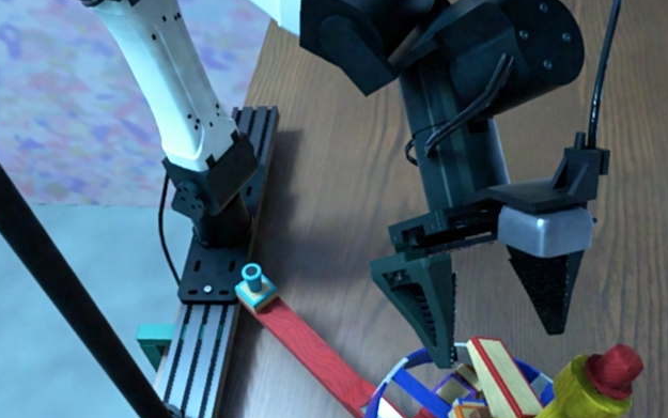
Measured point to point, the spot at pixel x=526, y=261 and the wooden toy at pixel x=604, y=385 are 0.104m apart.
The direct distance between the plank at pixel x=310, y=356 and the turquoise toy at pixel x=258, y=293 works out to 0.086m.
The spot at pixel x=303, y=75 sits 1.152m from the camera.
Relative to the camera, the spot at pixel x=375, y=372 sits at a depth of 0.806m.
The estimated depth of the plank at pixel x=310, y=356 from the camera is 0.770m.
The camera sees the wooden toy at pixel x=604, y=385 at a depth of 0.546m.
